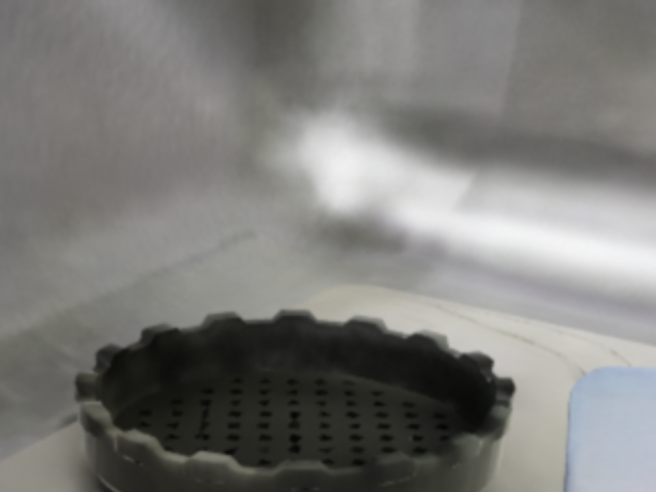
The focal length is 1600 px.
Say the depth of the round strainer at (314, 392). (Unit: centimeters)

29.9 centimetres

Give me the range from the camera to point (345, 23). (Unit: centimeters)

40.4 centimetres

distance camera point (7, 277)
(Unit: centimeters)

31.5 centimetres

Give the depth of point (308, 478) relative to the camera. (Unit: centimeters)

24.1 centimetres

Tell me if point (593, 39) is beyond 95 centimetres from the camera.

no

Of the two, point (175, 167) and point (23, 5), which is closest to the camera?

point (23, 5)

